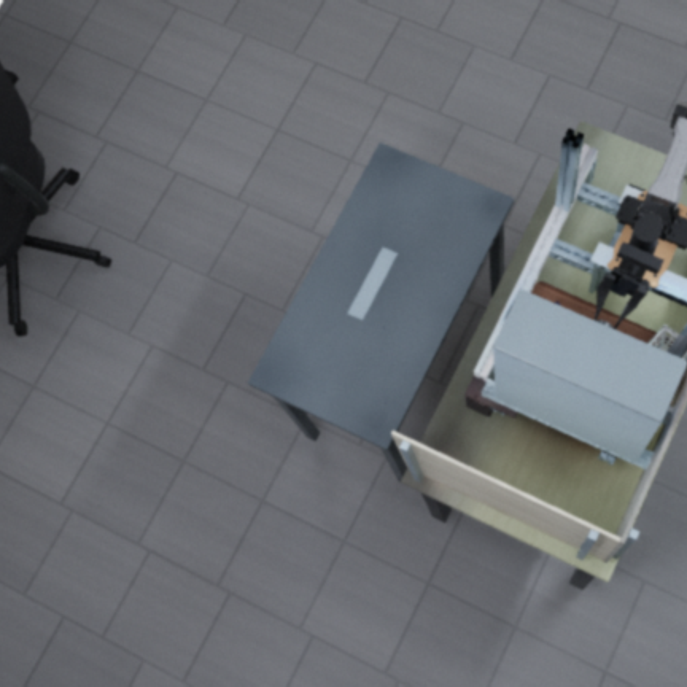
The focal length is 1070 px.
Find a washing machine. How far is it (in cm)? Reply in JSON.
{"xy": [566, 372], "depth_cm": 219.0}
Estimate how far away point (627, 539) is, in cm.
233.0
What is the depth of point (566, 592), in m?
3.37
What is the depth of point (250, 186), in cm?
386.4
